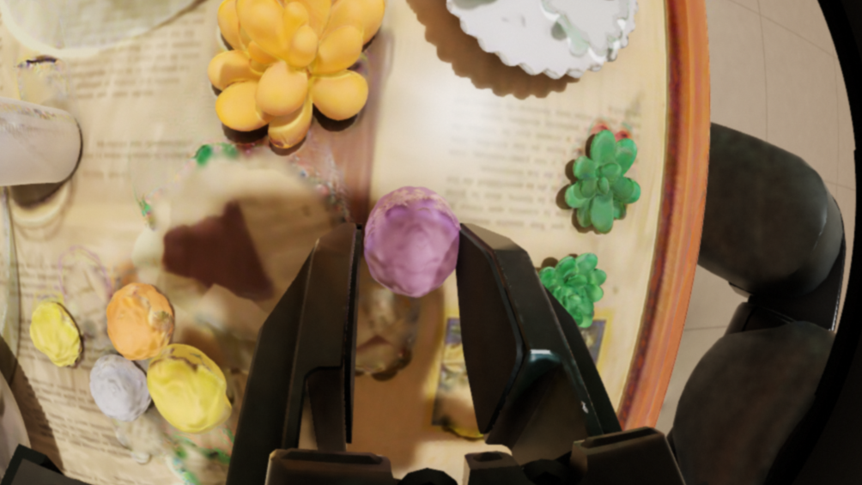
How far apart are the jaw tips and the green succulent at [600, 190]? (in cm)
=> 6.6 centimetres away.
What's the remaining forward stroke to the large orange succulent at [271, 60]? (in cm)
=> Approx. 2.9 centimetres.
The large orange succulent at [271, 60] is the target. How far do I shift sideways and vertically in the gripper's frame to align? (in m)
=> It's 0.039 metres to the left and 0.038 metres up in the gripper's frame.
